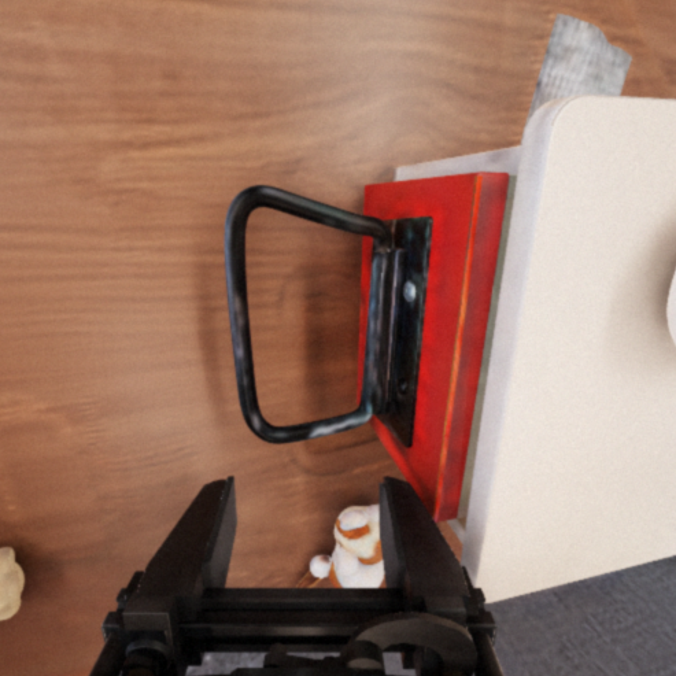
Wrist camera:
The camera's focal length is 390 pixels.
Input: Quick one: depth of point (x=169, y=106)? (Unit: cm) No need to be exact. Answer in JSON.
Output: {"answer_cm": 15}
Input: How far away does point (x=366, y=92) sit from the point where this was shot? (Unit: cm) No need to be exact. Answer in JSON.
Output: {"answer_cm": 17}
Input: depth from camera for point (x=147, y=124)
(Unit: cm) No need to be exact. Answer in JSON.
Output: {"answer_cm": 15}
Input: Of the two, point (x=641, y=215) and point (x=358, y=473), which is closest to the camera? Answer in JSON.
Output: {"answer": "point (x=641, y=215)"}
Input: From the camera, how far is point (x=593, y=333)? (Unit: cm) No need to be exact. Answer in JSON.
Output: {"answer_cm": 11}
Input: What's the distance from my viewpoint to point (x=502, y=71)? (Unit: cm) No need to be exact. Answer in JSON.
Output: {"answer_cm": 18}
